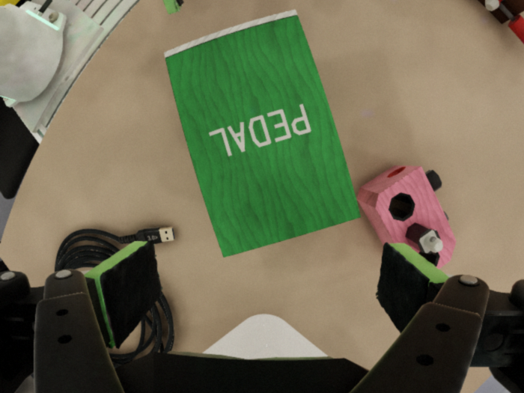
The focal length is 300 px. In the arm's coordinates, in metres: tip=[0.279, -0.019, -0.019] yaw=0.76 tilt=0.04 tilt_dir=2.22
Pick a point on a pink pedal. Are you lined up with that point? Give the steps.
Pink pedal: at (398, 203)
Where the gripper would land: (271, 240)
Error right in the picture ≈ 0.095 m
Error up in the picture ≈ 0.009 m
Picture right, in the arm's axes = (cos(yaw), sin(yaw)) = (cos(0.76), sin(0.76)) = (0.725, 0.689)
Picture up, in the arm's axes = (-sin(yaw), cos(yaw)) = (-0.689, 0.725)
Move = error right × picture right + error up × picture up = 0.095 × (0.725, 0.689) + 0.009 × (-0.689, 0.725) = (0.063, 0.072) m
New position = tip + move = (0.279, -0.019) + (0.063, 0.072) = (0.342, 0.053) m
Distance to move = √(0.063² + 0.072²) = 0.096 m
Lined up (within 0.02 m)? 0.096 ≥ 0.02, so no
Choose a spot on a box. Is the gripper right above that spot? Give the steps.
Box: at (243, 96)
Where the gripper would land: (271, 240)
Error right in the picture ≈ -0.014 m
Error up in the picture ≈ 0.071 m
Picture right, in the arm's axes = (cos(yaw), sin(yaw)) = (cos(0.76), sin(0.76)) = (0.725, 0.689)
Picture up, in the arm's axes = (-sin(yaw), cos(yaw)) = (-0.689, 0.725)
Move = error right × picture right + error up × picture up = -0.014 × (0.725, 0.689) + 0.071 × (-0.689, 0.725) = (-0.059, 0.042) m
New position = tip + move = (0.279, -0.019) + (-0.059, 0.042) = (0.220, 0.023) m
Distance to move = √((-0.059)² + 0.042²) = 0.072 m
Lined up (within 0.02 m)? 0.072 ≥ 0.02, so no
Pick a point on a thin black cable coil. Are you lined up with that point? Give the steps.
Thin black cable coil: at (156, 233)
Where the gripper would land: (271, 240)
Error right in the picture ≈ -0.106 m
Error up in the picture ≈ -0.019 m, after correcting for the viewing angle (in raw pixels, the point is above the landing spot)
Picture right, in the arm's axes = (cos(yaw), sin(yaw)) = (cos(0.76), sin(0.76)) = (0.725, 0.689)
Picture up, in the arm's axes = (-sin(yaw), cos(yaw)) = (-0.689, 0.725)
Move = error right × picture right + error up × picture up = -0.106 × (0.725, 0.689) + (-0.019) × (-0.689, 0.725) = (-0.064, -0.087) m
New position = tip + move = (0.279, -0.019) + (-0.064, -0.087) = (0.215, -0.106) m
Distance to move = √((-0.064)² + (-0.087)²) = 0.108 m
Lined up (within 0.02 m)? 0.108 ≥ 0.02, so no
